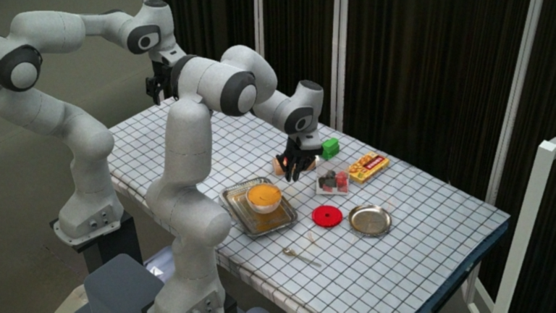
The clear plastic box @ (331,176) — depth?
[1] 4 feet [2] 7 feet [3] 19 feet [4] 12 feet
[2]

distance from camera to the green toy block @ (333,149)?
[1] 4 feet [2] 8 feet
[2]

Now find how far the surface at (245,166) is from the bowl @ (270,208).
1 foot

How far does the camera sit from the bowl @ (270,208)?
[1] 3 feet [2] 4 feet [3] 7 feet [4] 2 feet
[3]

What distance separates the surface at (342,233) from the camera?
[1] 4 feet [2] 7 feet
[2]

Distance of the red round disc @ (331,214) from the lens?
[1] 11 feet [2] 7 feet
[2]

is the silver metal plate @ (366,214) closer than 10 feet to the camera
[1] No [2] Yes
[2]

